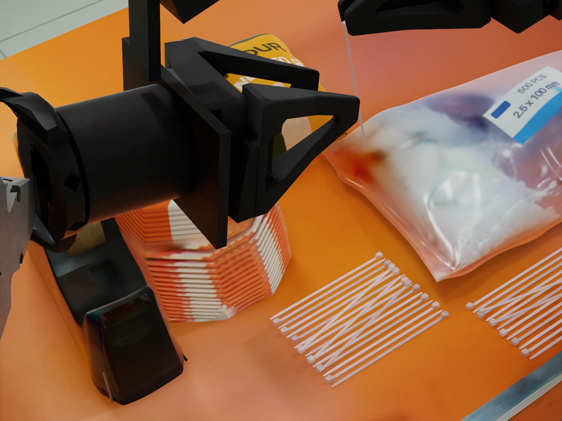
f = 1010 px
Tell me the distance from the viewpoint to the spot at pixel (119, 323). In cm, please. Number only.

62.2

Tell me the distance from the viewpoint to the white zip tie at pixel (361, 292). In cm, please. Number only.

70.2

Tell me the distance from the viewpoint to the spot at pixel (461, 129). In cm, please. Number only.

76.5

